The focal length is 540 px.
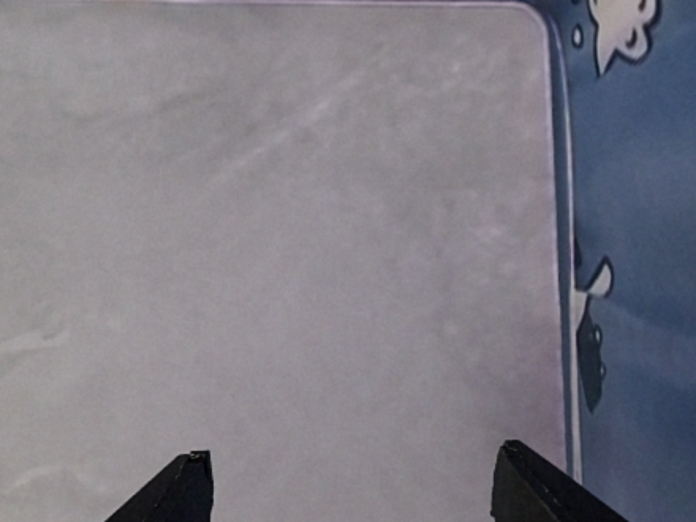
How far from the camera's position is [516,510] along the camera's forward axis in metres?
0.08

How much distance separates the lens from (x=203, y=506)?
0.09 meters

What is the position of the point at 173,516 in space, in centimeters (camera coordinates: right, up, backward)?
(-2.3, -3.4, -7.2)

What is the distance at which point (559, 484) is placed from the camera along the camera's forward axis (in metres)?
0.07

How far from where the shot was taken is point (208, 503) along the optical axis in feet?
0.30

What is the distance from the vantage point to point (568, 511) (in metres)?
0.07

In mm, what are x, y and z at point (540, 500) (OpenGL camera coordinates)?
(25, -31, -71)

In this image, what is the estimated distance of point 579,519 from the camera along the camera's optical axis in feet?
0.22

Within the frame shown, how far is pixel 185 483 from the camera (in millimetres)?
80

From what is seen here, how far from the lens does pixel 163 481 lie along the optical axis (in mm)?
81

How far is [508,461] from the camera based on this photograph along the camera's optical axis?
84mm
